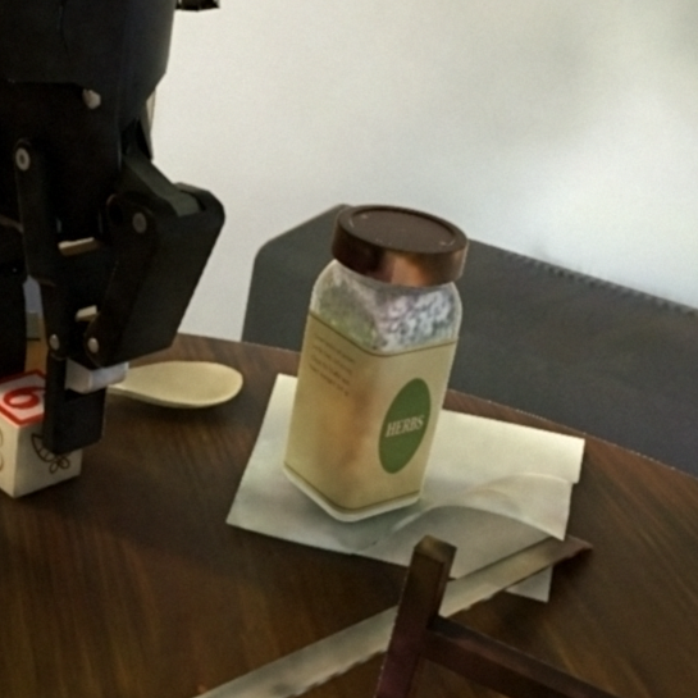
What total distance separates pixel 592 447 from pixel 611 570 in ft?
0.30

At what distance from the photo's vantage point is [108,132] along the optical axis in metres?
0.37

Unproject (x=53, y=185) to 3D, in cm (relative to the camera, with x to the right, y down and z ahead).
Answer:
(-8.9, -4.9, 38.4)

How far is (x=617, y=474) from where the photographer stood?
1.727 ft

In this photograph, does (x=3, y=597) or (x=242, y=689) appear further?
(x=3, y=597)

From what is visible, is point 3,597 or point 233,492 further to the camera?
point 233,492

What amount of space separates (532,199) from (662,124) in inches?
7.62

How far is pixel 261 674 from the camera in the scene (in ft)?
0.97

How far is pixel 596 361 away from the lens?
1450 mm

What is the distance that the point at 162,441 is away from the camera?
1.599 feet

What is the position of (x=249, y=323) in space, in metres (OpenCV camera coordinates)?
(-0.128, -0.032, 1.628)

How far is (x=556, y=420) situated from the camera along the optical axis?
146.6 cm

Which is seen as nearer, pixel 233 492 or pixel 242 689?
pixel 242 689

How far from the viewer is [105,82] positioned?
363 millimetres

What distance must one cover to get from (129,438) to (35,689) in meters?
0.15

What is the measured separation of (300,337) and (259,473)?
1.11 metres

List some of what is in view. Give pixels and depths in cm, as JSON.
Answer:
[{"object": "utensil", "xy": [218, 387], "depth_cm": 52.6}, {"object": "jar", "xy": [364, 400], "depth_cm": 43.2}]

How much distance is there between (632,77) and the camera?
1645 mm
